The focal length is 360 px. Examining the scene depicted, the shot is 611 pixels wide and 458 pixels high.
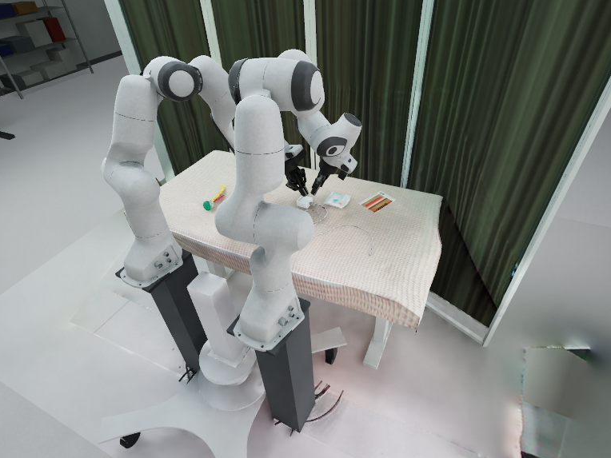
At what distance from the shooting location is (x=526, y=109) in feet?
3.741

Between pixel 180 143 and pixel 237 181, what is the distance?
173.0 centimetres

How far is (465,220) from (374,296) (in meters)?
0.633

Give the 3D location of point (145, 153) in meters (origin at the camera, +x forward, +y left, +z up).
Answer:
(1.099, 0.495, 0.231)

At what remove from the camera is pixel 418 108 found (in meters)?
1.440

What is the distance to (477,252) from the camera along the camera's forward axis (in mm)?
1542

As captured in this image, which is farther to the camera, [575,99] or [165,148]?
[165,148]

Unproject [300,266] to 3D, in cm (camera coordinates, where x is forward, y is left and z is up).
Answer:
(124.6, 1.9, -13.2)

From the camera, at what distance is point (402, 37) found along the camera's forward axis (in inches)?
52.41

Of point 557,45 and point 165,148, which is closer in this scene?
point 557,45

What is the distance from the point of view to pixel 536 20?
3.338ft

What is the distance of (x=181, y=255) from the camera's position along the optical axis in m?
1.293

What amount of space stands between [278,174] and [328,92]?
0.944 meters

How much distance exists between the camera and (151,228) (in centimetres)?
115.9

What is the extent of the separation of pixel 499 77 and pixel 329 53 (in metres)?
0.662

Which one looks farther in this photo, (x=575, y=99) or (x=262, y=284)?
(x=575, y=99)

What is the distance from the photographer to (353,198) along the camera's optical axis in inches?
60.48

